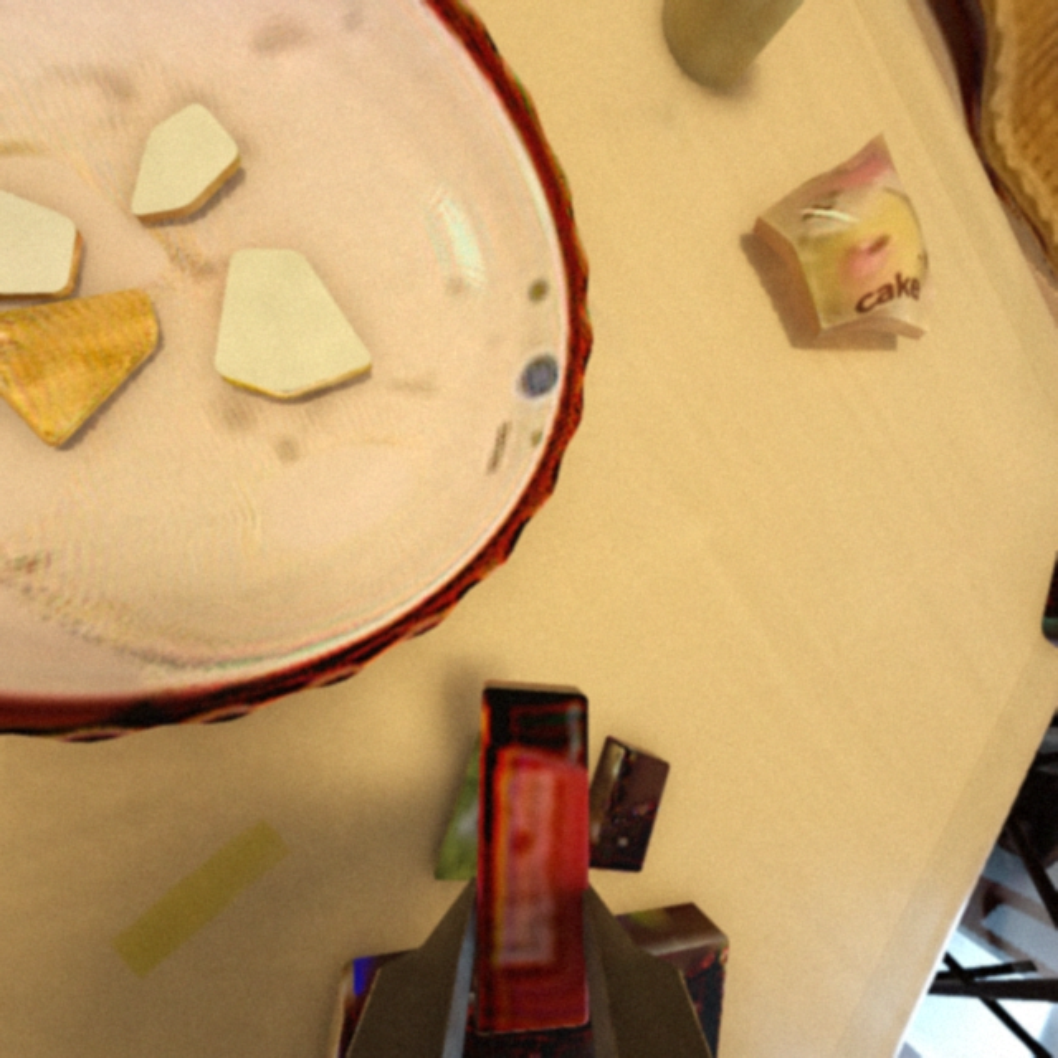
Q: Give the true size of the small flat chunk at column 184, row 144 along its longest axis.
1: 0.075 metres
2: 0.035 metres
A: 2
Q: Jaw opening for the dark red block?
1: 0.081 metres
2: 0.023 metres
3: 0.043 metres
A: 2
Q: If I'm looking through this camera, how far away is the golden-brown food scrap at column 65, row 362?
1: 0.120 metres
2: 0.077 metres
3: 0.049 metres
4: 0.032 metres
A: 1
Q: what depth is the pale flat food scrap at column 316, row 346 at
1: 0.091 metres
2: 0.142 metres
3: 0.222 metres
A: 2
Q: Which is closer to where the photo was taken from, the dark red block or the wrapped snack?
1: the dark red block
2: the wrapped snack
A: 1
